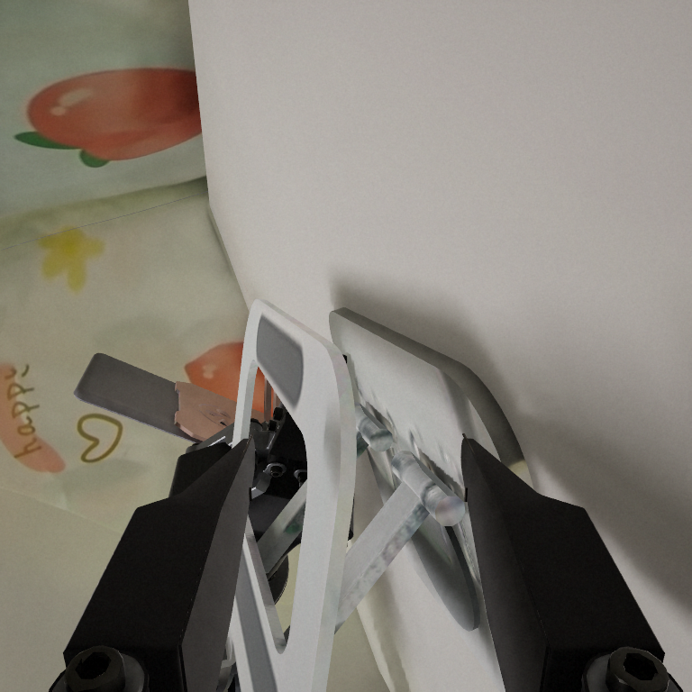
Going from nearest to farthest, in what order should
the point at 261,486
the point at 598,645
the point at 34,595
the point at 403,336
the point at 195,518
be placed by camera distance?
1. the point at 598,645
2. the point at 195,518
3. the point at 403,336
4. the point at 261,486
5. the point at 34,595

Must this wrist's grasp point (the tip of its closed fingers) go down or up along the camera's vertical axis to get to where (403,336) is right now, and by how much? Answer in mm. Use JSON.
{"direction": "up", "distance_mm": 22}

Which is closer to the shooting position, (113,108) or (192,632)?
(192,632)

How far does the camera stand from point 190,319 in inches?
30.51

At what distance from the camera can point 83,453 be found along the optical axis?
744 millimetres

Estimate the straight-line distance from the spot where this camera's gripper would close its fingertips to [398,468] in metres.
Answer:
0.062

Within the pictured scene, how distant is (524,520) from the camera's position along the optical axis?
9.0 centimetres

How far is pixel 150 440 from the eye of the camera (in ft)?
2.485

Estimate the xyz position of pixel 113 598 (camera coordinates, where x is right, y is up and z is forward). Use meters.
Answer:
(-0.027, -0.030, 0.075)

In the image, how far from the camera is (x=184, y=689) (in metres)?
0.071

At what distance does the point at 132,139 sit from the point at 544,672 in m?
0.623

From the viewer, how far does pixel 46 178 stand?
2.077ft

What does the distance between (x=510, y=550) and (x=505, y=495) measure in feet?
0.043

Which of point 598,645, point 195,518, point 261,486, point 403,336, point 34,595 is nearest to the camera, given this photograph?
point 598,645

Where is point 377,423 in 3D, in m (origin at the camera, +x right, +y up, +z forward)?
(0.011, -0.027, 0.219)

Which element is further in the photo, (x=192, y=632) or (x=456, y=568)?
(x=456, y=568)

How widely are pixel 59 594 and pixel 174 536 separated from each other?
2.482 ft

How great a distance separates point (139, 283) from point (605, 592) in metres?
0.755

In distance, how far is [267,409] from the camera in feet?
2.001

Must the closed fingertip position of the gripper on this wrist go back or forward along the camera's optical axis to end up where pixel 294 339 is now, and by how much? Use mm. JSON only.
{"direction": "forward", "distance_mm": 39}

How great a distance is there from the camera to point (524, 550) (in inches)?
3.30

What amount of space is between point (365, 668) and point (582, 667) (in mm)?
809

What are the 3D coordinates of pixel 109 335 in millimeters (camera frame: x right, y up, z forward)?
(-278, 12, 755)

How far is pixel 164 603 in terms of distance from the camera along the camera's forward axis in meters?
0.075

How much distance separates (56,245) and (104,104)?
0.284 meters

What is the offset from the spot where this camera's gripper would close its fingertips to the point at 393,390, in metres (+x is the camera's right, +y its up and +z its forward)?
(0.012, 0.005, 0.069)

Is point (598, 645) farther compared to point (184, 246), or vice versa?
point (184, 246)
